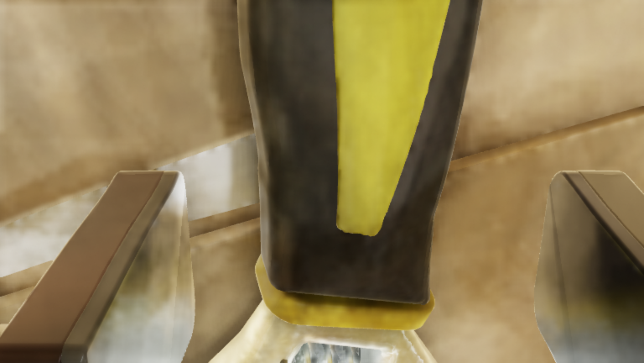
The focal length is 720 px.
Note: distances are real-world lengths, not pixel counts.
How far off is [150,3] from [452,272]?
0.068m

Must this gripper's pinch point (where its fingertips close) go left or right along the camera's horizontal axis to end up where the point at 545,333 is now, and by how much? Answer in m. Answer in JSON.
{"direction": "right", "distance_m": 0.021}

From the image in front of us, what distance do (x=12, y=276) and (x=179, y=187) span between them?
0.132 feet

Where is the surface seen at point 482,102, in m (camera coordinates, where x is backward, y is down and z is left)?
(-0.109, -0.012, -0.024)

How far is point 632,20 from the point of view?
0.353 feet

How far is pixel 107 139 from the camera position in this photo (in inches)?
3.83

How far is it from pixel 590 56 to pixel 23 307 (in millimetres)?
88

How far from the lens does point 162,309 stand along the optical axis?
0.073m

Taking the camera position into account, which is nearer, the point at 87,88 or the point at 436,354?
the point at 87,88

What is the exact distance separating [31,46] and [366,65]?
0.042 metres

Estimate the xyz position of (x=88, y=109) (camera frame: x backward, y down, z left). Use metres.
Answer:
(-0.094, -0.009, 0.030)

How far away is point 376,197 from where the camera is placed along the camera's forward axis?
8.9cm

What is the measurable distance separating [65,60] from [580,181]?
6.3cm

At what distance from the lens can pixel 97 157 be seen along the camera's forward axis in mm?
98

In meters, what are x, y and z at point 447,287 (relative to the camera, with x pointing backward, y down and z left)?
(-0.127, 0.019, -0.022)

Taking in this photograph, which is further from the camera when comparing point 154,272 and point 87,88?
point 87,88

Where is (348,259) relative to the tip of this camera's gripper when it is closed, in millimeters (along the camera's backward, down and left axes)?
(-4, 4, 2)

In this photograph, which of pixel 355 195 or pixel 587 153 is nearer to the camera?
pixel 355 195

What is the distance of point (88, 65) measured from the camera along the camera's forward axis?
0.091 m

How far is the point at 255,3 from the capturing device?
75 mm

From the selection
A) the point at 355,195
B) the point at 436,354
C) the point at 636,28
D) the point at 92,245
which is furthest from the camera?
the point at 436,354

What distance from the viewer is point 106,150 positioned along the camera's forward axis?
9.8cm

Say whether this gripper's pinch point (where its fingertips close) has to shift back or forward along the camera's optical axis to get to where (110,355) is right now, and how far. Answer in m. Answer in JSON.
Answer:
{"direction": "back", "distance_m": 0.034}

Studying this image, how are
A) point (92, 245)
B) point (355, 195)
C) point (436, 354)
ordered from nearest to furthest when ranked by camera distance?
1. point (92, 245)
2. point (355, 195)
3. point (436, 354)

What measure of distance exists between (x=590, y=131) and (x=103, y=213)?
0.078 m

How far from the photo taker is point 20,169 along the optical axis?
0.096m

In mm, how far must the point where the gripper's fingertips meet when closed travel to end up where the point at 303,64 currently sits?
24
